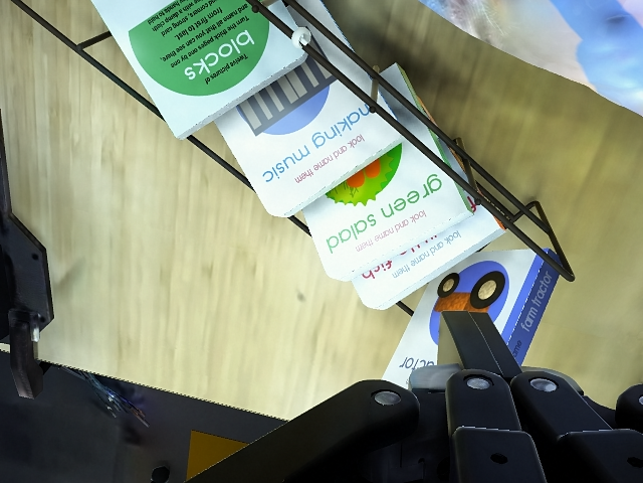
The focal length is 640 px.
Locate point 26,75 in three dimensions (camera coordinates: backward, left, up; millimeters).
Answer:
(-422, 195, 109)

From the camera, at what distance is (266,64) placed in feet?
1.141

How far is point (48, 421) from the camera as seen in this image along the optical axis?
1.673 m

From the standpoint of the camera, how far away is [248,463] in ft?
0.319

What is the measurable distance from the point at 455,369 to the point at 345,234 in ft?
0.762

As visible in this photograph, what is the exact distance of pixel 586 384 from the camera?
18.58 inches

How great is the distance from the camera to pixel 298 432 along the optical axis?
105 mm

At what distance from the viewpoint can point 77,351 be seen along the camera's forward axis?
52.9 centimetres

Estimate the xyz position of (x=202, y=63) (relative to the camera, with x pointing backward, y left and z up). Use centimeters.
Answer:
(-35.0, 6.5, 9.7)

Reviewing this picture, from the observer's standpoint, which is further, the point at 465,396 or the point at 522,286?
the point at 522,286

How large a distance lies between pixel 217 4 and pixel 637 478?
0.322m

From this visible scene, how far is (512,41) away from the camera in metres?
0.305

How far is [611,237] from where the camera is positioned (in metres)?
0.416

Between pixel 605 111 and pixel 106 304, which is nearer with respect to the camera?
pixel 605 111

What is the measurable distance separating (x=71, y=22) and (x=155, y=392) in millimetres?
1301

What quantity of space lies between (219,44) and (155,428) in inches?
57.23

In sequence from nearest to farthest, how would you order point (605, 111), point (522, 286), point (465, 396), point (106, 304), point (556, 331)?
point (465, 396) < point (522, 286) < point (605, 111) < point (556, 331) < point (106, 304)
